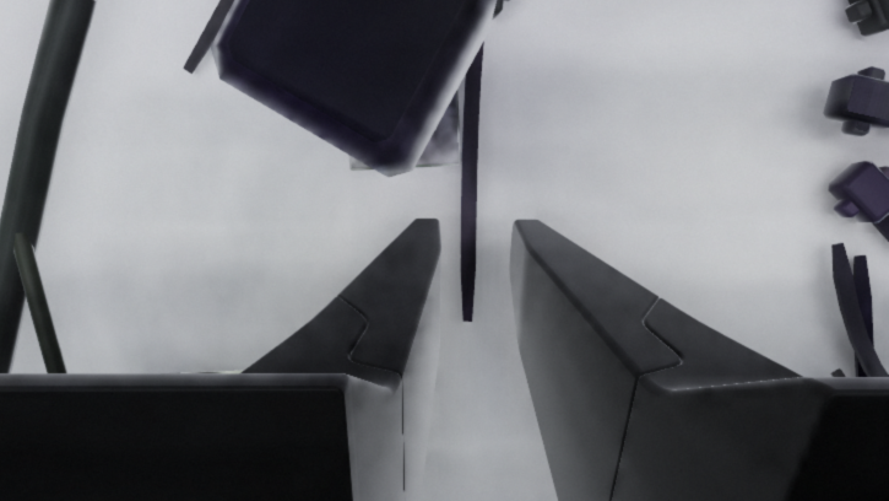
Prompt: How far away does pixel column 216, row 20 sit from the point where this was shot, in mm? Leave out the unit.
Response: 117

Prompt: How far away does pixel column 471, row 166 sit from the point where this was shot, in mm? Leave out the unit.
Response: 118

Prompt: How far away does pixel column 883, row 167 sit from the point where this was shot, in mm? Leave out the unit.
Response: 113

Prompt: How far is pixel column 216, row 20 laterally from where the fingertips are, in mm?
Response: left: 46

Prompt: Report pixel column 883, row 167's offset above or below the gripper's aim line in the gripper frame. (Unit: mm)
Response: up: 12

